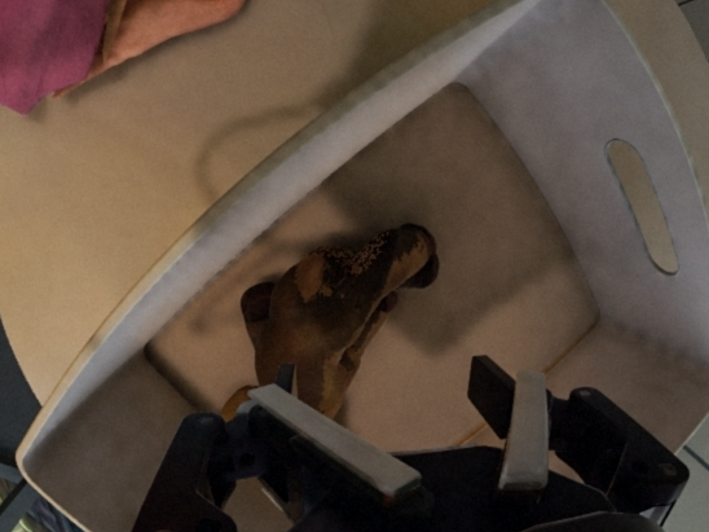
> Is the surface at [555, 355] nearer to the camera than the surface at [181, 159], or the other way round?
the surface at [181, 159]
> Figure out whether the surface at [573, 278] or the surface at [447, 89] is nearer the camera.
the surface at [447, 89]
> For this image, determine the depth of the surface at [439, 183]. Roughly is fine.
around 28 cm
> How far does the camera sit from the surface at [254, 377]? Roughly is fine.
around 29 cm
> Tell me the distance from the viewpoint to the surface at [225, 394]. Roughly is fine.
around 29 cm
